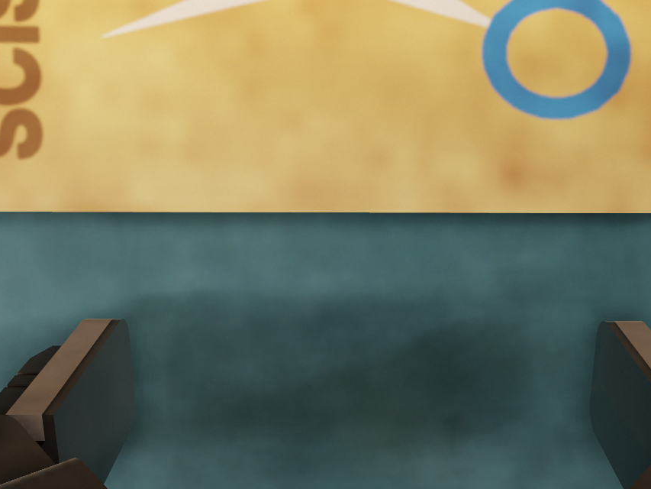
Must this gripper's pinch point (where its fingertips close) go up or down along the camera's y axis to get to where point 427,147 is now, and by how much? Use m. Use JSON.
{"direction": "up", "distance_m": 0.038}

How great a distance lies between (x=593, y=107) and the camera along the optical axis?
0.470 feet

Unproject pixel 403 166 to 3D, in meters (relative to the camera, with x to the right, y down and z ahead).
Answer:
(0.014, -0.014, 0.143)

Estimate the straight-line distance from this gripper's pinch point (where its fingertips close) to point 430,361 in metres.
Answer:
0.02

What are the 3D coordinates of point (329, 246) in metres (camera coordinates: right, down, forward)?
(0.001, 0.000, 0.164)

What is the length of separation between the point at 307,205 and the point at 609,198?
5.4 centimetres

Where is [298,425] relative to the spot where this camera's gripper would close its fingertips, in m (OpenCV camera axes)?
(-0.012, 0.016, 0.011)

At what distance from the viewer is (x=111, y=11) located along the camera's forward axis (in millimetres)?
141

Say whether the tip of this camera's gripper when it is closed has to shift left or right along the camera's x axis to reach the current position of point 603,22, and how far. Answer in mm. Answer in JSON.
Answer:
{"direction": "right", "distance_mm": 42}

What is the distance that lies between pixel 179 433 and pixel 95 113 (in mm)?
66

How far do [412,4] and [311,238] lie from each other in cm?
4.9

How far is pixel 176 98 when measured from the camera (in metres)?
0.14

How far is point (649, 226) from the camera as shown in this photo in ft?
0.54

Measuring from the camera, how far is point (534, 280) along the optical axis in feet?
0.54

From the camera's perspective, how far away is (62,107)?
14.2 centimetres

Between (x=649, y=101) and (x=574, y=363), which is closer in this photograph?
(x=649, y=101)

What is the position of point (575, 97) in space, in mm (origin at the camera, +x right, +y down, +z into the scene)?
(44, -26, 143)

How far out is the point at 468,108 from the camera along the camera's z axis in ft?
0.47

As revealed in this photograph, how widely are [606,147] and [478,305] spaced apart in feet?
0.14

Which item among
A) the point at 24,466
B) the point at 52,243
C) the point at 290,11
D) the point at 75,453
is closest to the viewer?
the point at 24,466

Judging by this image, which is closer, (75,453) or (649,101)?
(75,453)

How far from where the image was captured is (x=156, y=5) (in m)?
0.14

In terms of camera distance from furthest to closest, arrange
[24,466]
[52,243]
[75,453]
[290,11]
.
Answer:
[52,243], [290,11], [75,453], [24,466]

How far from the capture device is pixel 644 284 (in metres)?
0.17

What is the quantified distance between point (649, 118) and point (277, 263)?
0.246 feet

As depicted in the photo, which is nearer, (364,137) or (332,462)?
(364,137)
